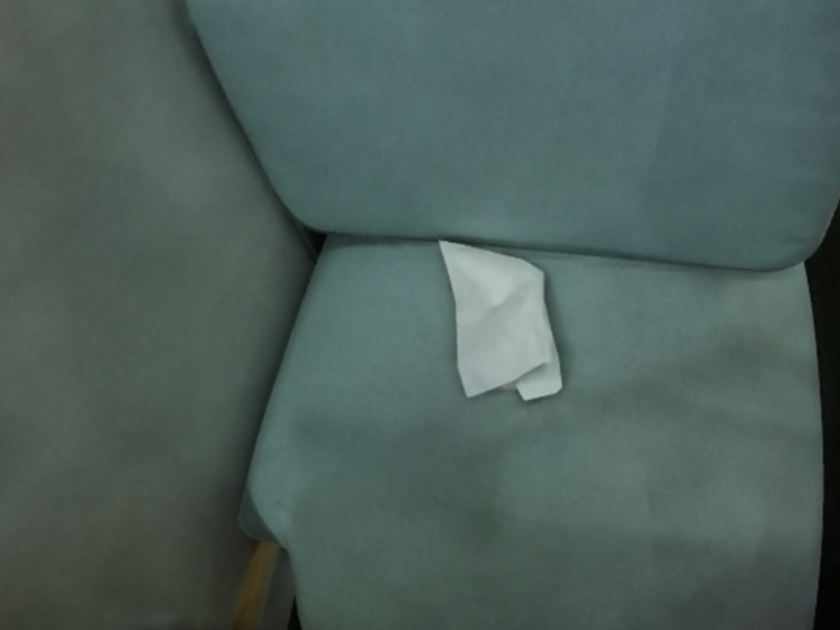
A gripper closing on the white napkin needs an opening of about 92 mm.
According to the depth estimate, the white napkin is 497 mm from the camera.
